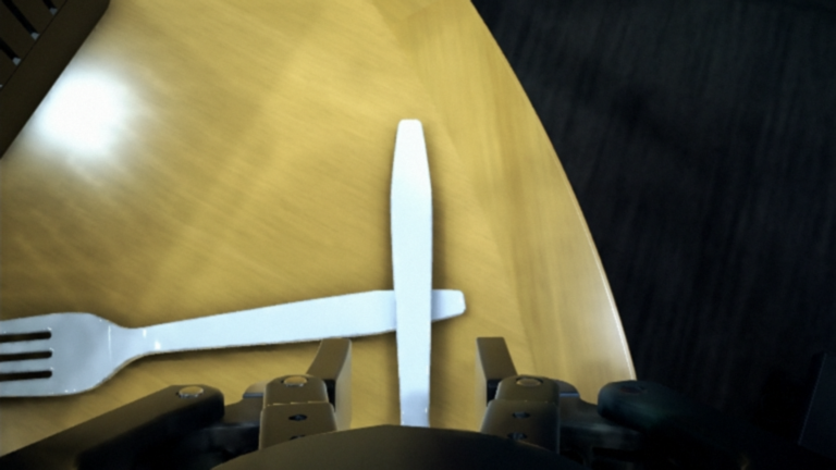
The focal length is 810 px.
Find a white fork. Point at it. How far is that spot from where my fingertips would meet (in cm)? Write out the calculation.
Where the fingertips would meet: at (413, 379), depth ≈ 20.2 cm
White fork: at (409, 328), depth ≈ 24.6 cm
Forward = object depth − fingertip depth = 24.6 − 20.2 = 4.4 cm
Right of the fingertips ≈ -0.1 cm
Down from the fingertips ≈ -0.8 cm
Distance = √(forward² + right² + down²) = √(4.4² + (-0.1)² + (-0.8)²) = 4.5 cm
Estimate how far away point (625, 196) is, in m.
0.846
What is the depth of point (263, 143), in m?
0.273
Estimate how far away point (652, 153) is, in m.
0.859
